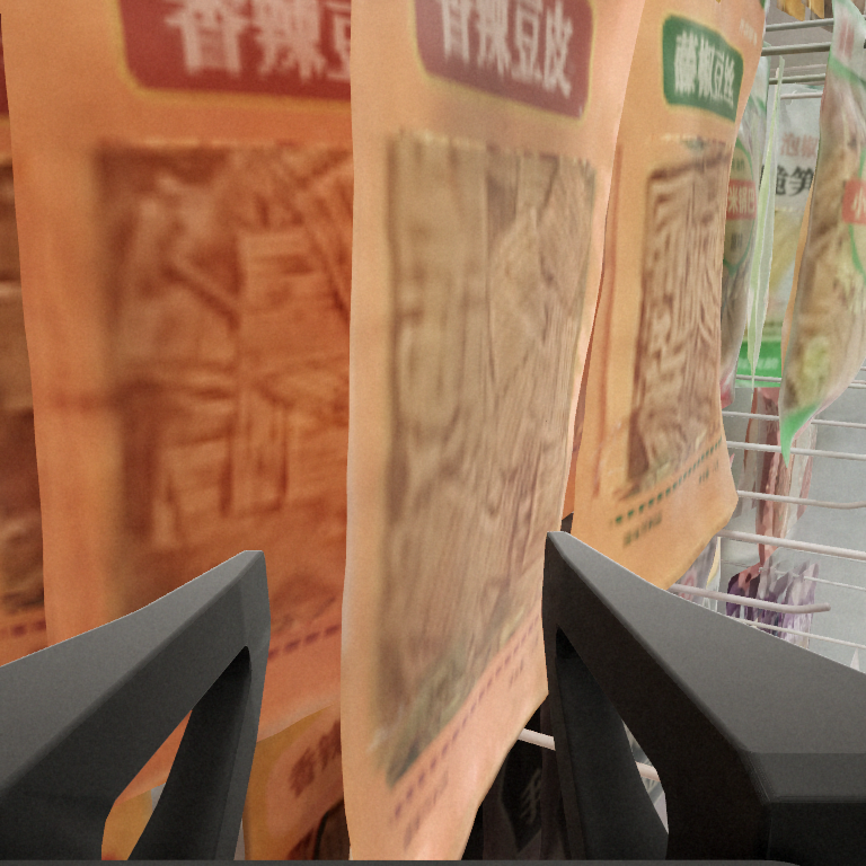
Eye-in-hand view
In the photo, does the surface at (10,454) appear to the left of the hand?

Yes

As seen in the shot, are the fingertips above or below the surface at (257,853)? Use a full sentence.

In the shot, the fingertips are above the surface at (257,853).

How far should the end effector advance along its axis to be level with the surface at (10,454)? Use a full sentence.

The surface at (10,454) lies ahead of the gripper tips, along the gripper axis, by 118 mm.

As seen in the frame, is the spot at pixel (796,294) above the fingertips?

Yes.

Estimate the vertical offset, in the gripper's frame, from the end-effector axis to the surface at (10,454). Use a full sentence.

For the arm to point straight at the surface at (10,454), its up/down shift in gripper coordinates is 40 mm down.

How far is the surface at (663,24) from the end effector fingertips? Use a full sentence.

The straight-line distance between the gripper tips and the surface at (663,24) is 260 mm.

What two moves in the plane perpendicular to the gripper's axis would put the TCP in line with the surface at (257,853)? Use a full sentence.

The in-plane displacement from the gripper axis to the surface at (257,853) amounts to 65 mm to the left and 234 mm down.

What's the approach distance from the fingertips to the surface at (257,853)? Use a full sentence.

Counting only the direction the gripper points, the surface at (257,853) is ahead of the jaw tips by 150 mm.

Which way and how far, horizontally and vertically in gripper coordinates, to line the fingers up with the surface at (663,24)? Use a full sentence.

To center the surface at (663,24) on the tool axis, the gripper moves 83 mm to the right and 63 mm up.

